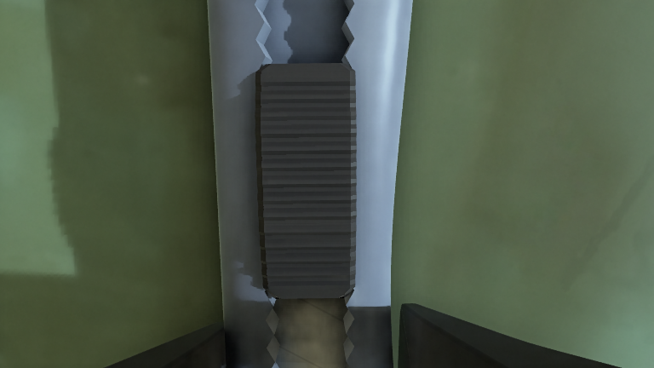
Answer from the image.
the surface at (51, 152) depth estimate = 8.7 cm
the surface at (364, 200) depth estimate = 6.4 cm
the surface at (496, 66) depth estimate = 8.4 cm
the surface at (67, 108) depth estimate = 8.6 cm
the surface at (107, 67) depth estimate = 8.5 cm
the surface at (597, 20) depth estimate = 8.3 cm
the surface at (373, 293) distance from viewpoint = 6.7 cm
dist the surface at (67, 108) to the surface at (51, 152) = 0.9 cm
